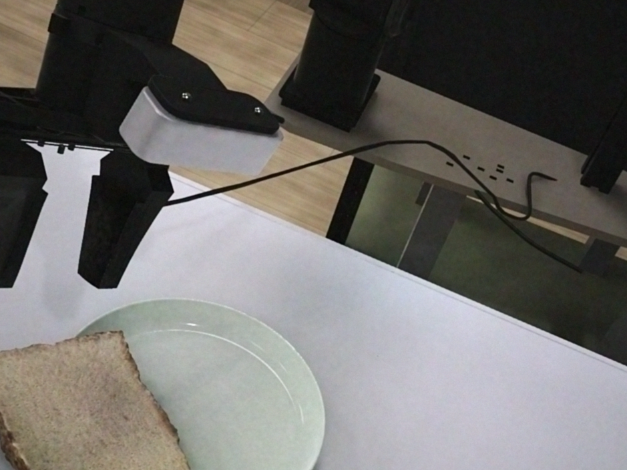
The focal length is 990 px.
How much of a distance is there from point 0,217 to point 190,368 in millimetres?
254

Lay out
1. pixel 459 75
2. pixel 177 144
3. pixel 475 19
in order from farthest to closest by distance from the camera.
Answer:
pixel 475 19
pixel 459 75
pixel 177 144

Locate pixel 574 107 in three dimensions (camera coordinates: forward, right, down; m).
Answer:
(1.156, 0.305, -0.149)

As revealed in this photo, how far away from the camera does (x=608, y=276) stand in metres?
1.587

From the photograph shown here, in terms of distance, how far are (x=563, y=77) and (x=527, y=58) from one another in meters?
0.050

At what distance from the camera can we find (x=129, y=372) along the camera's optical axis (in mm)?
643

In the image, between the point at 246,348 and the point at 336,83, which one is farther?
the point at 336,83

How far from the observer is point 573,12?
52.68 inches

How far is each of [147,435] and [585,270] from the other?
1109 mm

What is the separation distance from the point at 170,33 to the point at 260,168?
0.079 meters

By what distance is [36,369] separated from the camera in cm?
61.1

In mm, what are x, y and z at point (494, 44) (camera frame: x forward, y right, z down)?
(1216, 221, -233)

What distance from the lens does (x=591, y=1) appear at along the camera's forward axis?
1.380 metres

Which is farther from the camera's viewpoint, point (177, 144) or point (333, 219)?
point (333, 219)

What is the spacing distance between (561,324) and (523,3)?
0.476 m

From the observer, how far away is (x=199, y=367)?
2.270ft

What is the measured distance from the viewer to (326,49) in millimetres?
904

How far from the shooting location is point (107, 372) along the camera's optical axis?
634 mm

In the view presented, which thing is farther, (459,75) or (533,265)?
(533,265)

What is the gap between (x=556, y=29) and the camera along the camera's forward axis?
1288mm

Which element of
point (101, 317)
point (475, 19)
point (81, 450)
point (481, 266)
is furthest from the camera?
point (481, 266)

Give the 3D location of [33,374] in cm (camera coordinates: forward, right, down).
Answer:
(60.7, -17.1, 8.5)

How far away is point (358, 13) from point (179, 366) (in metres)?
0.368
